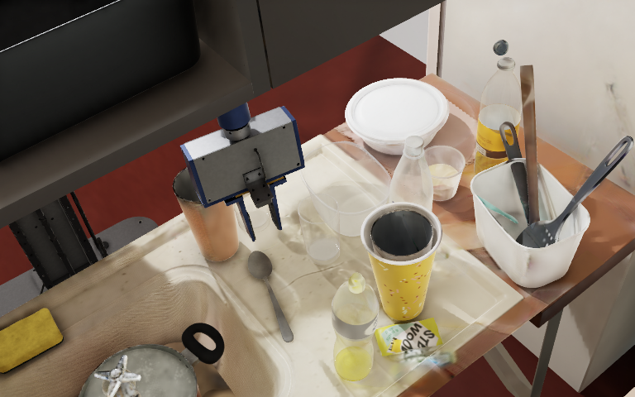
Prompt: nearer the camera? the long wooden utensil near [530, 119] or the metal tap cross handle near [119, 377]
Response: the metal tap cross handle

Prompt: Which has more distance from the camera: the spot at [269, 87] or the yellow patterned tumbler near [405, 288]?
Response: the yellow patterned tumbler near [405, 288]

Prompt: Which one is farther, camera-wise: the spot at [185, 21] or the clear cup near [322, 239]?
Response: the clear cup near [322, 239]

